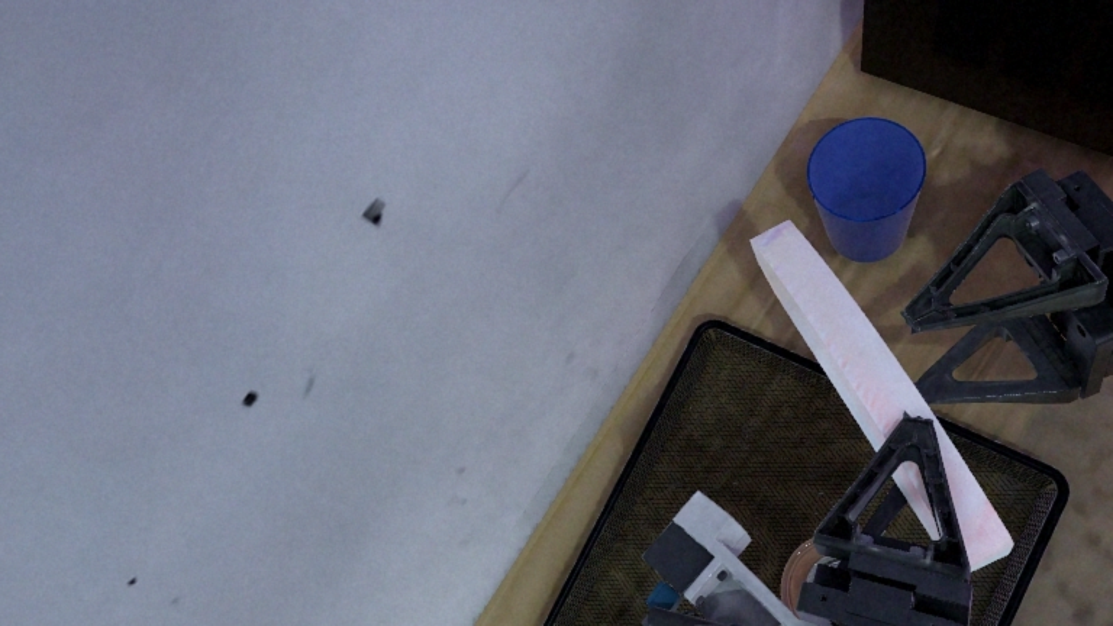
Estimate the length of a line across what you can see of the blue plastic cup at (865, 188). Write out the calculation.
True span ≈ 7.4 cm
Edges: (807, 169), (915, 205)
Span in the image = √((915 - 807)² + (205 - 169)²) = 114 px
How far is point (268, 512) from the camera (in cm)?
42.4
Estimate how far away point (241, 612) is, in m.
0.447
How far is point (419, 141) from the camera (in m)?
0.381
